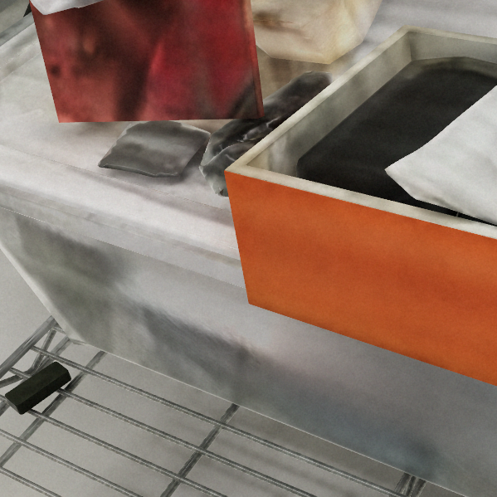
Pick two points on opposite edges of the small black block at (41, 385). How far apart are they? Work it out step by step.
Physical span ≈ 3.8 cm
Endpoints: (10, 406), (66, 369)
Apparent span = √((66 − 10)² + (406 − 369)²) = 67 px
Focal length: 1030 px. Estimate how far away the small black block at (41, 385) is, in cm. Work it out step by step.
Depth = focal length × physical span / apparent span = 1030 × 3.8 / 67 = 58.4 cm
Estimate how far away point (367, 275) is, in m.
0.353
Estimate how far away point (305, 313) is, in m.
0.381
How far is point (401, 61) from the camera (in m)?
0.447
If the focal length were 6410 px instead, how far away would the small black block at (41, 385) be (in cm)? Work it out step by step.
Depth = focal length × physical span / apparent span = 6410 × 3.8 / 67 = 363.6 cm
